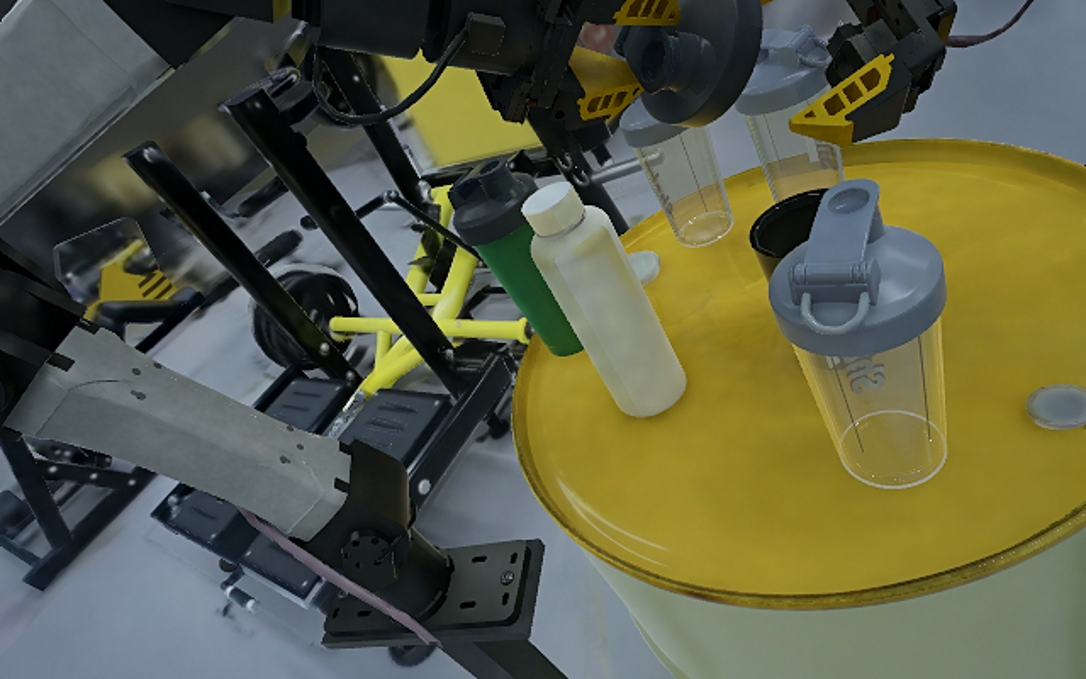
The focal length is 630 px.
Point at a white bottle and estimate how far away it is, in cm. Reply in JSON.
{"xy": [630, 347], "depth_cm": 54.6}
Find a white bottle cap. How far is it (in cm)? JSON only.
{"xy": [554, 213], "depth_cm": 48.2}
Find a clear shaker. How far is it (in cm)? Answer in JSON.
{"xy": [884, 415], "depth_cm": 38.7}
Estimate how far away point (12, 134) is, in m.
0.29
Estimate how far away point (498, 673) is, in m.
0.60
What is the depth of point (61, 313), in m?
0.38
